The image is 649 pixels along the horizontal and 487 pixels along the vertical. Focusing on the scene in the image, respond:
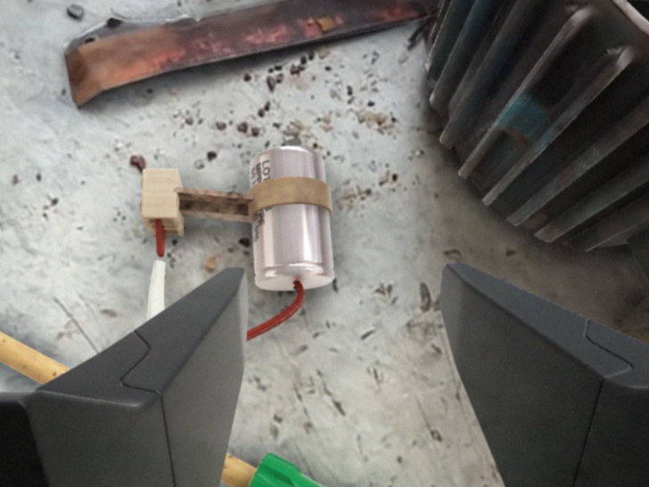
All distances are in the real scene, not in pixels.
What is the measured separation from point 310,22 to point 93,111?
102 mm

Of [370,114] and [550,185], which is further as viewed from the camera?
[370,114]

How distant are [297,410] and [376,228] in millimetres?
78

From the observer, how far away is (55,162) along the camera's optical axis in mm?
218

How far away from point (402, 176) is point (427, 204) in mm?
16

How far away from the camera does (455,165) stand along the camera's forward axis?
0.740 feet

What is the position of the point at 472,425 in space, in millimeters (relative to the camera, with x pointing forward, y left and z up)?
(197, -55, -68)

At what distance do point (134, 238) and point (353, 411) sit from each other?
109mm

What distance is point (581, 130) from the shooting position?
0.15 metres

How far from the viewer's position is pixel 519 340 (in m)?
0.08

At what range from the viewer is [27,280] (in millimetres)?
205

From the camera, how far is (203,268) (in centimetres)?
20.9

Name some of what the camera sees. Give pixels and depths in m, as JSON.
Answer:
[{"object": "rusty metal strip", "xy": [127, 61], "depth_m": 0.227}, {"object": "electrical component", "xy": [292, 173], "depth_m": 0.190}]

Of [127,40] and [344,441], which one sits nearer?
[344,441]

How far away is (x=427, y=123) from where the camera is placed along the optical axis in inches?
9.08

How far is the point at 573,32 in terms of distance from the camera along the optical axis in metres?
0.13

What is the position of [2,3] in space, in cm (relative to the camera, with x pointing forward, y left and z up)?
(23.8, 14.4, 10.7)

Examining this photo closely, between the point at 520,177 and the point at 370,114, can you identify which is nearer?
the point at 520,177
